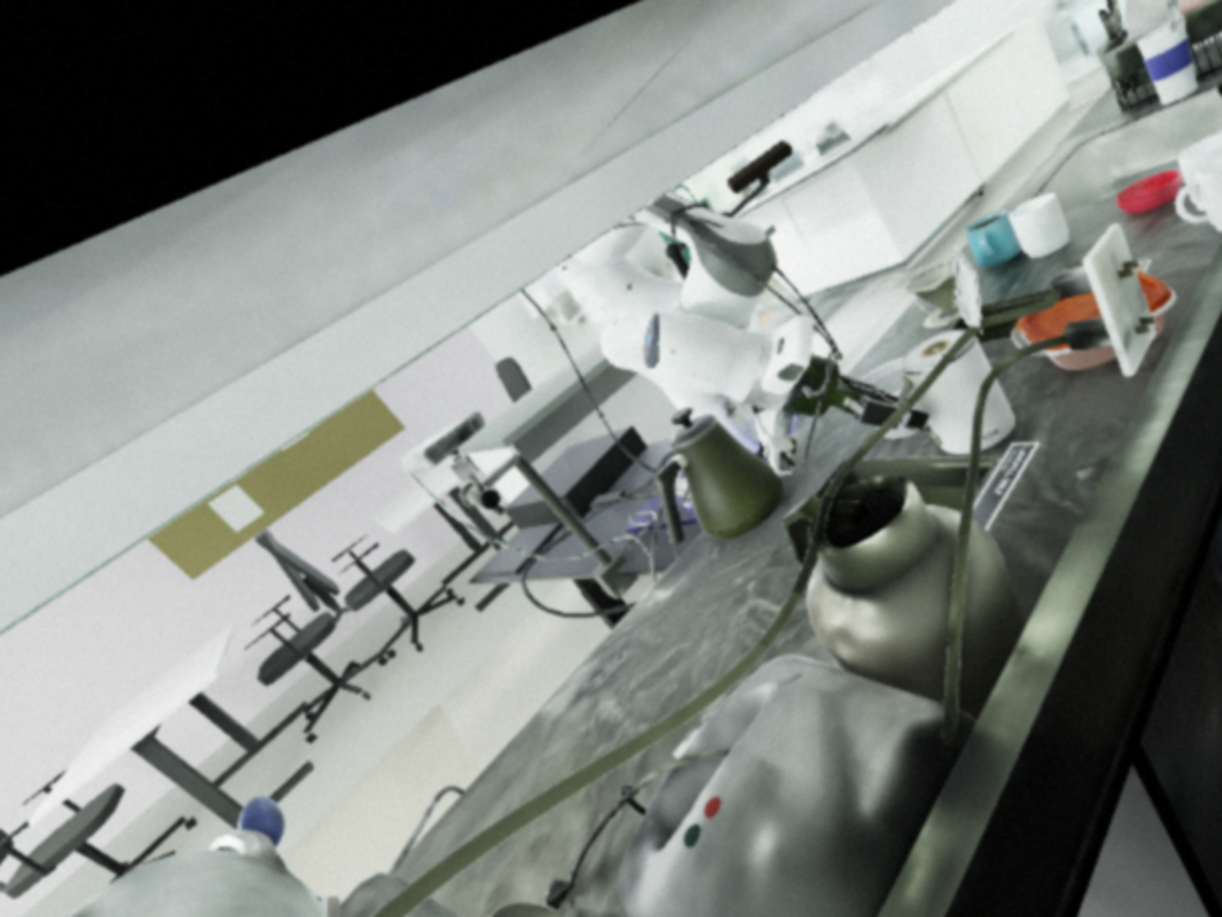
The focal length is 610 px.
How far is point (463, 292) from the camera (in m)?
0.48
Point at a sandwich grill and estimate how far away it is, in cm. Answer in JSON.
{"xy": [746, 895], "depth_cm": 35.7}
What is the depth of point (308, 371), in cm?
41.7
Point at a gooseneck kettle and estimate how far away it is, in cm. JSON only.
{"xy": [722, 489], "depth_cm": 89.1}
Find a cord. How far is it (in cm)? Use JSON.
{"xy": [537, 807], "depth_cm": 25.8}
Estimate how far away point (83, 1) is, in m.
0.14
